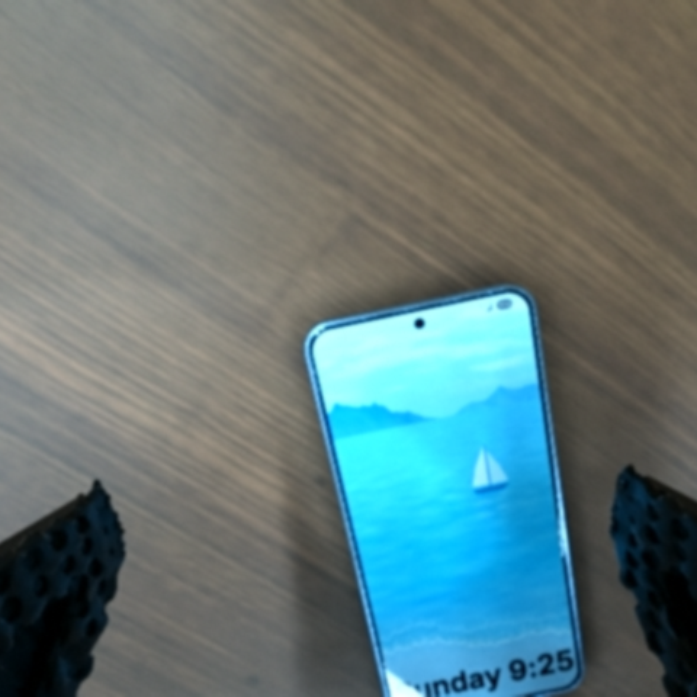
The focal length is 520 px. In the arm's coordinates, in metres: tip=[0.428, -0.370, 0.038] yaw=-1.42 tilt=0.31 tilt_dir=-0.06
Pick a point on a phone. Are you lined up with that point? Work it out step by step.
Phone: pixel (450, 420)
Spot straight below the gripper: (349, 405)
Gap right in the picture ≈ 0.031 m
Gap up in the picture ≈ -0.006 m
Picture right, in the arm's axes = (cos(yaw), sin(yaw)) = (cos(-1.42), sin(-1.42)) = (0.150, -0.989)
Picture up, in the arm's axes = (-sin(yaw), cos(yaw)) = (0.989, 0.150)
Move = gap right × picture right + gap up × picture up = 0.031 × (0.150, -0.989) + (-0.006) × (0.989, 0.150) = (-0.001, -0.032) m
Target = tip + move = (0.428, -0.370) + (-0.001, -0.032) = (0.427, -0.402) m
Length of the move = √((-0.001)² + (-0.032)²) = 0.032 m
Lined up (within 0.02 m)? 0.032 ≥ 0.02, so no
